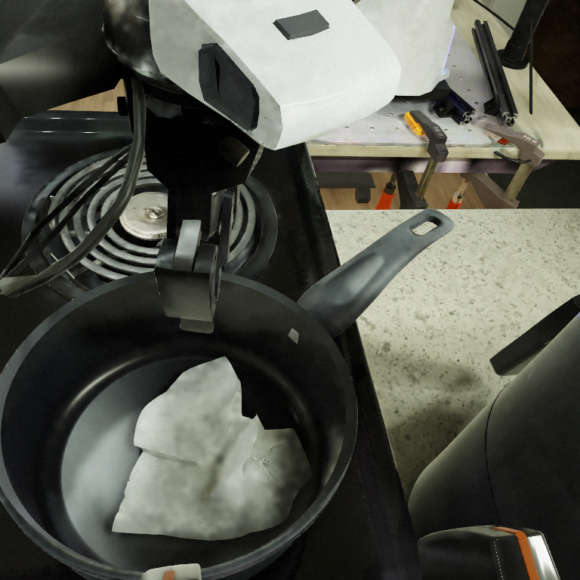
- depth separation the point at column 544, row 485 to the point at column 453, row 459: 10.0 centimetres.
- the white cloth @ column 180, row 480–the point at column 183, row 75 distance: 23.9 centimetres.
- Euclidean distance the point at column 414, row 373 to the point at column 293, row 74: 37.4 centimetres.
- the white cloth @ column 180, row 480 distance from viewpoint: 33.4 centimetres.
